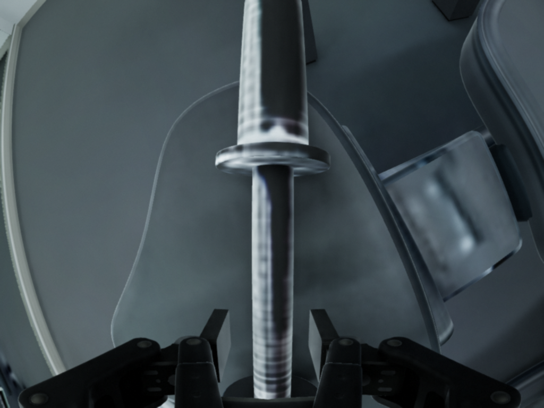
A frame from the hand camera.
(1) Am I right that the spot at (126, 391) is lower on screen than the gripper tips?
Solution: yes
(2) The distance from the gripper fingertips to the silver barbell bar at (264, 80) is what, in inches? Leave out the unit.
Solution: 5.5
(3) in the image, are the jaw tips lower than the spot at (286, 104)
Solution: yes
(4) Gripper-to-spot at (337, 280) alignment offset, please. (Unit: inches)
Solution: 1.9 to the right and 0.5 up
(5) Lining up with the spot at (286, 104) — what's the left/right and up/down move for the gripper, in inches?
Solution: 0.4 to the right and 4.9 up
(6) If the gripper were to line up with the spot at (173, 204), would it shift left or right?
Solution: left
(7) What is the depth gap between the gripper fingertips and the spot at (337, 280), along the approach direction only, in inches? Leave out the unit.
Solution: 2.1
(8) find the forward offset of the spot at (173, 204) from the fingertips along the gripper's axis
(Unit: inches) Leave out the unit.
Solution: 3.6
